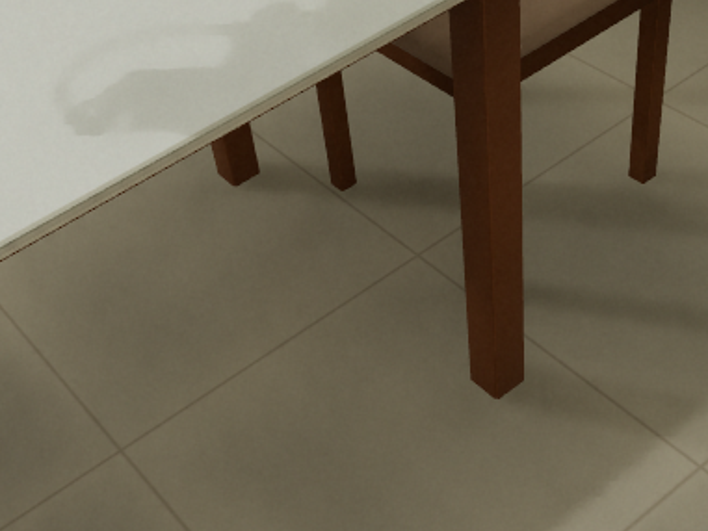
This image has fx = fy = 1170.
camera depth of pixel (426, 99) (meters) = 2.32
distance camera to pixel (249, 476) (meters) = 1.72
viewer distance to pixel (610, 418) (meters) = 1.73
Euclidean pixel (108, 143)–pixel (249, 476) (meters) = 0.81
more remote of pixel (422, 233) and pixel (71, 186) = pixel (422, 233)
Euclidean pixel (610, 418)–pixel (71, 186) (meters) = 1.00
